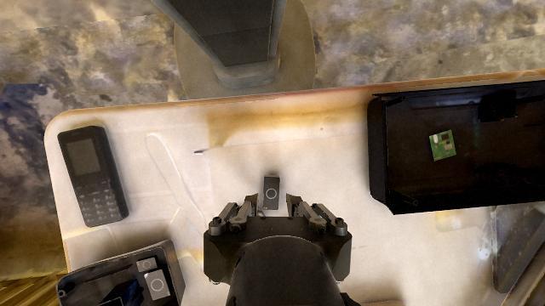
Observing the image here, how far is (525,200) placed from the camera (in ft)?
0.637

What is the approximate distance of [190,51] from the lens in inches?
27.31

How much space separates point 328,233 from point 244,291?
70 mm

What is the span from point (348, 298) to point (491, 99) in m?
0.330

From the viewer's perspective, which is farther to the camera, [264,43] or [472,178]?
[264,43]

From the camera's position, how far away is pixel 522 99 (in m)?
0.217

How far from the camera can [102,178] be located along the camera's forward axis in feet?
0.721

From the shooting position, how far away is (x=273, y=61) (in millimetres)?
631

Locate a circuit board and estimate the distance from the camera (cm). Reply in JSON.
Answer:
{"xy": [443, 140], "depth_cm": 23.7}

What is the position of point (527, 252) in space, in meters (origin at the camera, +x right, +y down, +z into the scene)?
(0.351, 0.137, 0.254)

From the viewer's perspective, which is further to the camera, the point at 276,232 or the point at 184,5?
the point at 184,5

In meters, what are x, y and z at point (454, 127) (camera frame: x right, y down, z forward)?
(0.236, -0.034, 0.239)

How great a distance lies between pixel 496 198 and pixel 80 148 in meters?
0.476

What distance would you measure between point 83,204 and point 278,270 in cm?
27.8

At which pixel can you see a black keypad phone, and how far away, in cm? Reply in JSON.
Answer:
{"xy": [97, 200], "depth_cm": 22.2}

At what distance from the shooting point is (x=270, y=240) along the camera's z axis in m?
0.086

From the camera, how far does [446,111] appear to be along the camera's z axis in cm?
23.7

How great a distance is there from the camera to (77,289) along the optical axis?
22.6 cm

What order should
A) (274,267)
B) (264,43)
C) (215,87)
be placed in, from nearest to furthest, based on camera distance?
(274,267)
(264,43)
(215,87)
